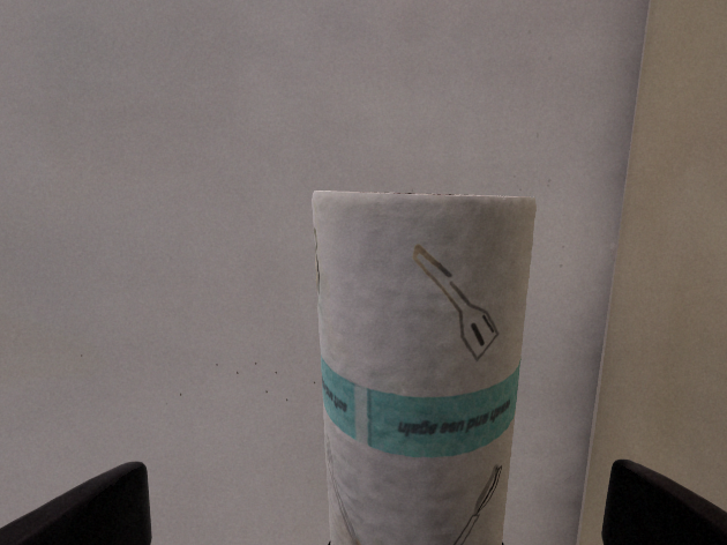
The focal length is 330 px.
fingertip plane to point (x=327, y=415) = 5.6 centimetres
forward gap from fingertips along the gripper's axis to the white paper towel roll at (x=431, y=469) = 3.4 centimetres
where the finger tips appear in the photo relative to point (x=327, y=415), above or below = below
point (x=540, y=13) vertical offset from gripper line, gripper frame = up 28.0 centimetres
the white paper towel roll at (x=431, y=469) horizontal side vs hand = right
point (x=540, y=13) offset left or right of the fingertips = right 15.6 centimetres
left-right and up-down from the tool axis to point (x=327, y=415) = left 2.1 centimetres, down 1.2 centimetres
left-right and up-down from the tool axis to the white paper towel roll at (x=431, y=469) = right 1.6 centimetres, down 1.8 centimetres
